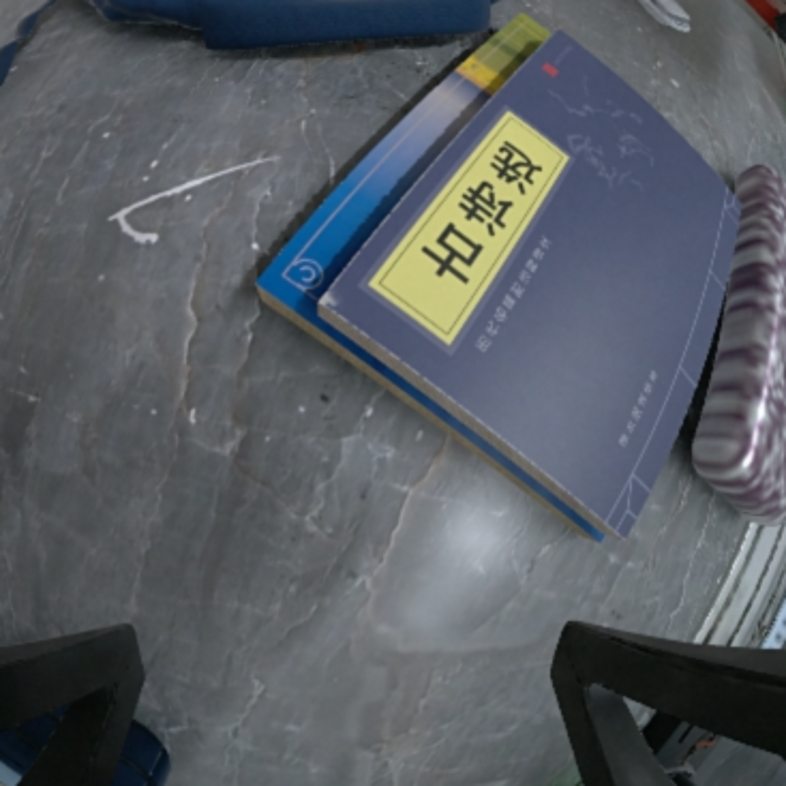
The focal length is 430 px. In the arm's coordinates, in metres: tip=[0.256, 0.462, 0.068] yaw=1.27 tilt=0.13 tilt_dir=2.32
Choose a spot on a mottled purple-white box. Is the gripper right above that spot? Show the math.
Mottled purple-white box: pixel (727, 446)
Where the gripper would land: (333, 567)
Offset right in the picture ≈ 0.155 m
Offset up in the picture ≈ 0.039 m
Picture right, in the arm's axes = (cos(yaw), sin(yaw)) = (cos(1.27), sin(1.27)) = (0.296, 0.955)
Picture up, in the arm's axes = (-sin(yaw), cos(yaw)) = (-0.955, 0.296)
Move = offset right * picture right + offset up * picture up = 0.155 * (0.296, 0.955) + 0.039 * (-0.955, 0.296) = (0.009, 0.160) m
Target = tip + move = (0.256, 0.462) + (0.009, 0.160) = (0.265, 0.622) m
Distance to move = sqrt(0.009^2 + 0.160^2) = 0.160 m
Lined up (within 0.02 m)? 0.160 >= 0.02, so no
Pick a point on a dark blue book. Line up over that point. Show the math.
Dark blue book: pixel (602, 285)
Where the gripper would land: (333, 567)
Offset right in the picture ≈ 0.087 m
Offset up in the picture ≈ 0.094 m
Picture right, in the arm's axes = (cos(yaw), sin(yaw)) = (cos(1.27), sin(1.27)) = (0.296, 0.955)
Picture up, in the arm's axes = (-sin(yaw), cos(yaw)) = (-0.955, 0.296)
Move = offset right * picture right + offset up * picture up = 0.087 * (0.296, 0.955) + 0.094 * (-0.955, 0.296) = (-0.064, 0.111) m
Target = tip + move = (0.256, 0.462) + (-0.064, 0.111) = (0.192, 0.573) m
Distance to move = sqrt((-0.064)^2 + 0.111^2) = 0.128 m
Lined up before the move (within 0.02 m)? 0.128 >= 0.02, so no
